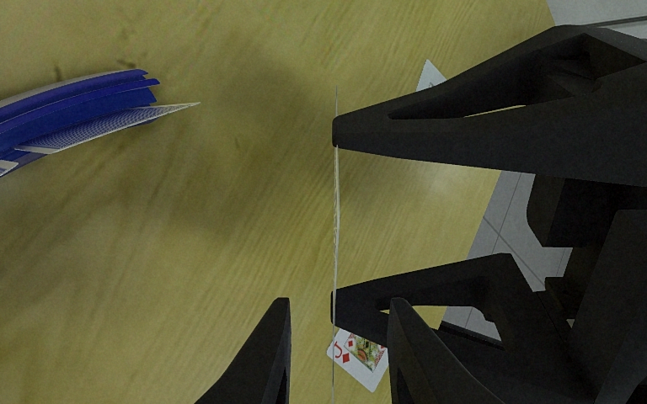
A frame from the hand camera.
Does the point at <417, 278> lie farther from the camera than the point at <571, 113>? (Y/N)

Y.

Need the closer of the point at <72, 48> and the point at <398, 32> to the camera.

The point at <72, 48>.

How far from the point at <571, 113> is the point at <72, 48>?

Roughly 24.2 cm.

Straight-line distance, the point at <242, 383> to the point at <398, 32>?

Roughly 39.6 cm.

